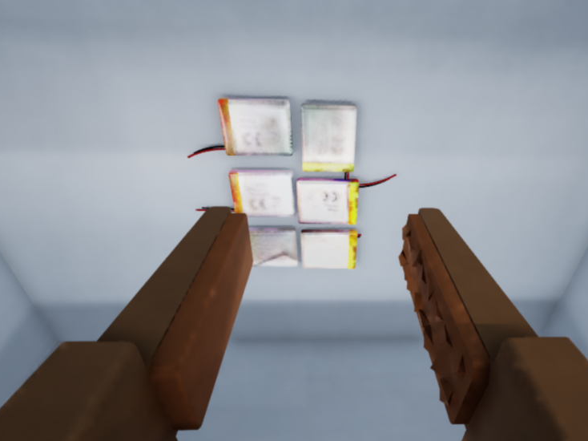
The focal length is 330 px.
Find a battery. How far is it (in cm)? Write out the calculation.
Position in the image: (259, 198)
Edge pixels: (231, 193), (294, 193)
Apparent size = 294 - 231 = 63 px
Physical size ≈ 2.7 cm
Distance = focal length × physical size / apparent size = 330 × 2.7 / 63 = 14.1 cm
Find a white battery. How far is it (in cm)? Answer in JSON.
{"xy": [314, 200], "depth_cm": 14.8}
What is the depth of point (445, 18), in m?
0.12
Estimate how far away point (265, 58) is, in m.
0.12
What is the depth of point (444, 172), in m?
0.15
